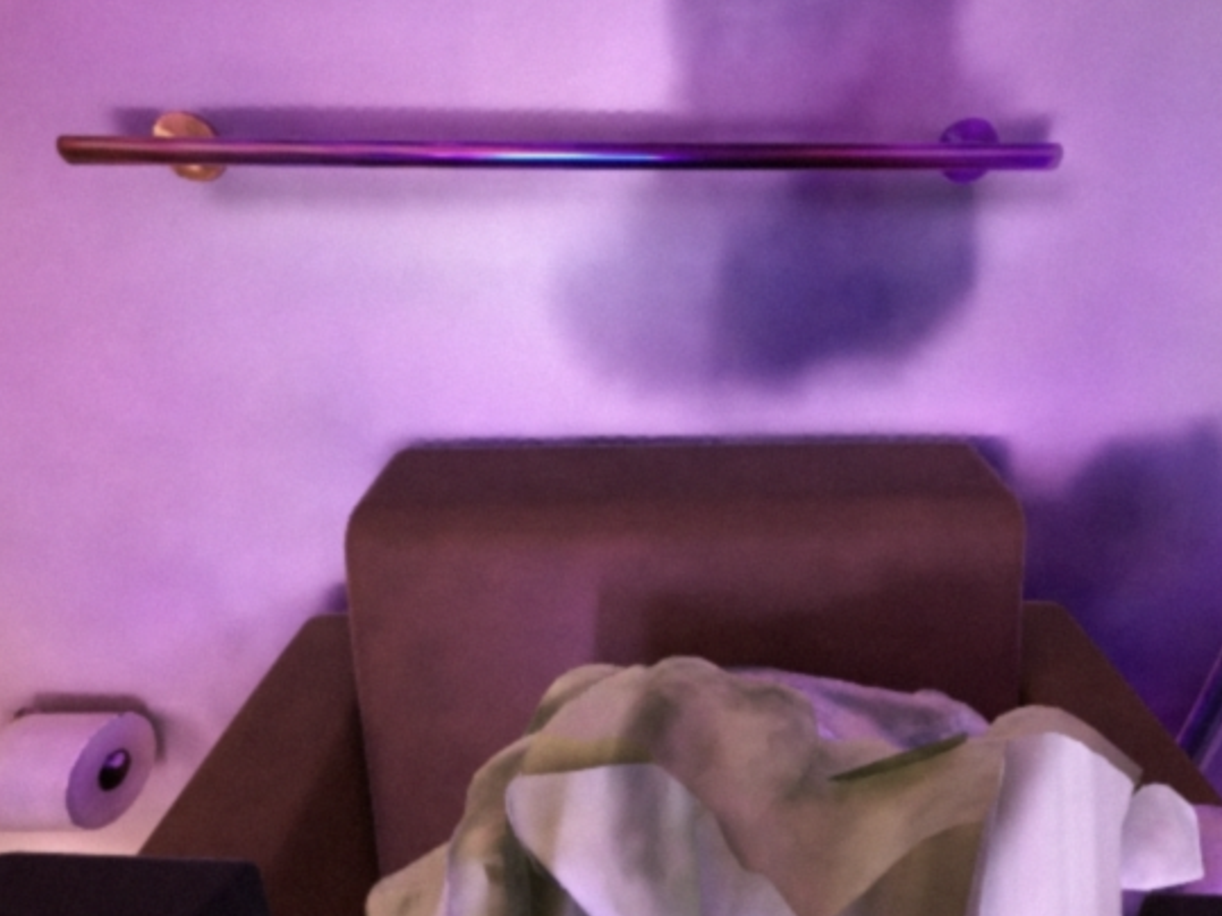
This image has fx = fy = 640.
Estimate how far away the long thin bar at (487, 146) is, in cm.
44.0
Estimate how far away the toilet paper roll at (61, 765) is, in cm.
65.1
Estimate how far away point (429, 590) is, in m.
0.506
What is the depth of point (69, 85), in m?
0.481
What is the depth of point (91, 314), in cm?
55.8
